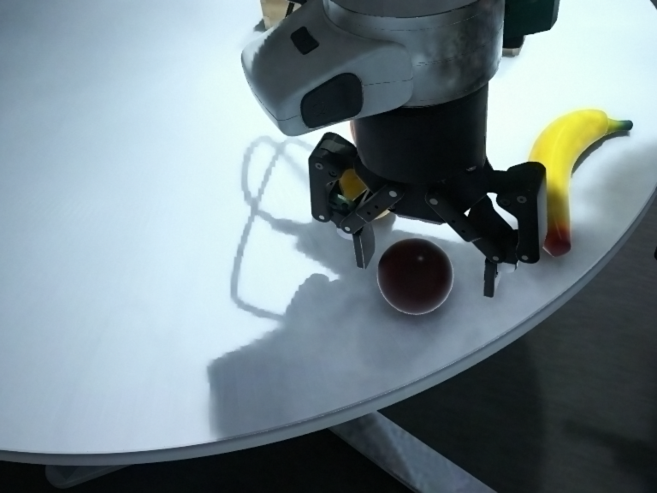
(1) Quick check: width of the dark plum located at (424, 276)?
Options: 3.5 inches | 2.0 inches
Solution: 2.0 inches
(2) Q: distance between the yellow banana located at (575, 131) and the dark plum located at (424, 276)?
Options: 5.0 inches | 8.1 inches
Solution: 8.1 inches
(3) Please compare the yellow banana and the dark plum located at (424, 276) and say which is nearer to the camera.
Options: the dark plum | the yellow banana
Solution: the dark plum
